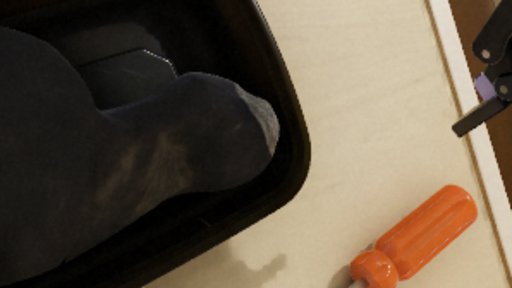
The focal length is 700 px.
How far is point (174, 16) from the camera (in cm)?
39.3
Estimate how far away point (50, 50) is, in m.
0.30
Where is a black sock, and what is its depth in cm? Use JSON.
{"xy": [18, 194], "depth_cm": 25.7}
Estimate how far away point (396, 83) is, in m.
0.47
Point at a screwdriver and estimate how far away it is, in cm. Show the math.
Pixel: (442, 213)
Opposite edges: (372, 249), (400, 281)
Apparent size = √((400 - 372)² + (281 - 249)²) = 43 px
True size ≈ 2.4 cm
Depth = focal length · true size / apparent size = 700 · 2.4 / 43 = 39.1 cm
